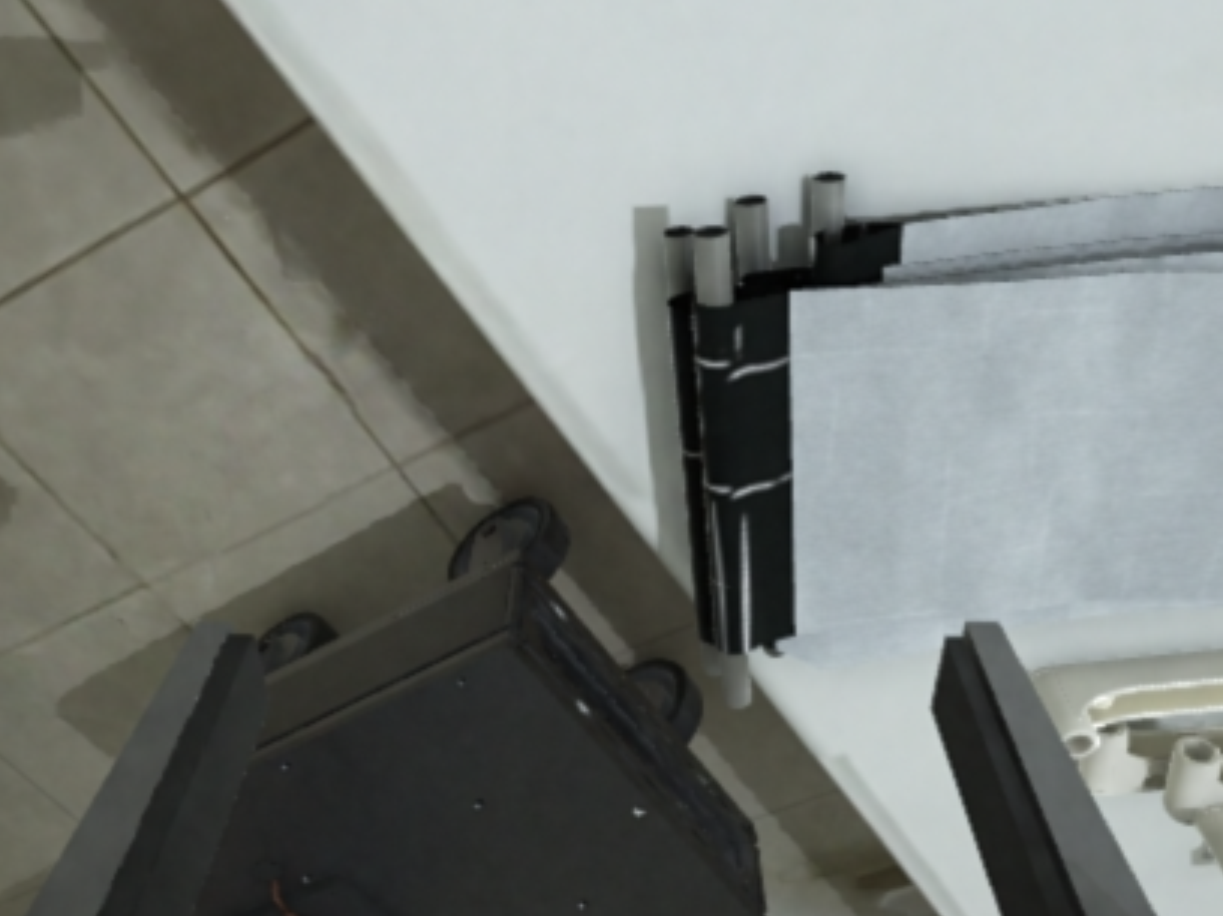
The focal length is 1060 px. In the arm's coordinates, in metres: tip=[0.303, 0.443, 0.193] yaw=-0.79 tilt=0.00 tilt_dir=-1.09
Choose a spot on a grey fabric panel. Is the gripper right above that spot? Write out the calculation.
Grey fabric panel: pixel (951, 464)
Spot straight below the gripper: (609, 151)
Error right in the image ≈ 0.107 m
Error up in the image ≈ -0.092 m
Image right, in the arm's axes = (cos(yaw), sin(yaw)) = (cos(-0.79), sin(-0.79)) = (0.704, -0.710)
Image up, in the arm's axes = (-sin(yaw), cos(yaw)) = (0.710, 0.704)
Move = error right × image right + error up × image up = 0.107 × (0.704, -0.710) + (-0.092) × (0.710, 0.704) = (0.010, -0.141) m
Goal = tip + move = (0.303, 0.443) + (0.010, -0.141) = (0.313, 0.302) m
Distance to move = √(0.010² + (-0.141)²) = 0.141 m
Lined up (within 0.02 m)? 0.141 ≥ 0.02, so no
